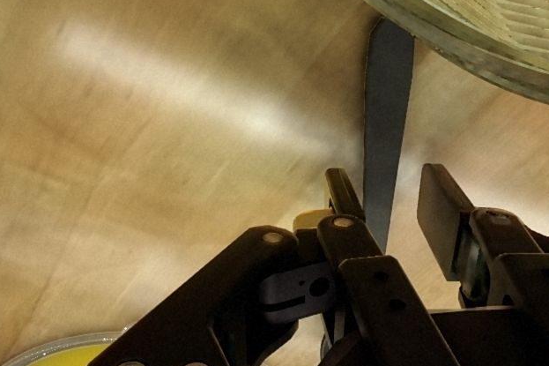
hand-frame displacement to the spot at pixel x=78, y=326 = left by 12.1 centimeters; down by 7.2 centimeters; forward by 2.3 centimeters
